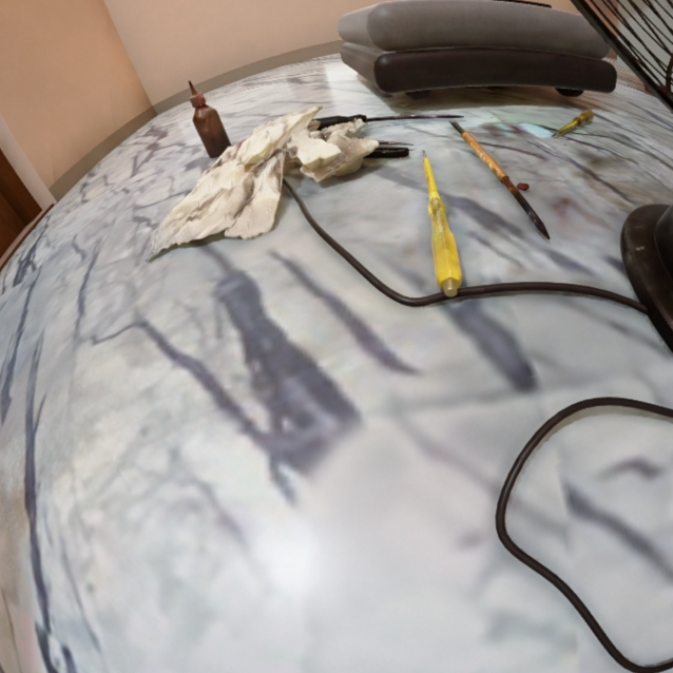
### Which one is more distant from the lens: the yellow screwdriver at x=448, y=280 or the brown bottle at x=220, y=141?
the brown bottle

### Which one is more distant from the lens: the black power cord at x=669, y=412 or the white rag at x=225, y=191?
the white rag

### Which one is more distant from the lens: the point at x=293, y=164 or the point at x=220, y=145?
the point at x=220, y=145

### Which one is more distant from the lens: the point at x=377, y=58 or the point at x=299, y=49?
the point at x=299, y=49

### Which one is more distant from the lens: the point at x=365, y=117 or the point at x=243, y=214?
the point at x=365, y=117

### What's the distance to the point at x=200, y=202 from the camera position?
0.339 m

### Straight-line distance, the brown bottle at x=220, y=141 to the black power cord at x=669, y=412?
0.636 m

### what's the real distance the yellow screwdriver at x=448, y=280 to the white rag at x=225, y=191
0.257 m

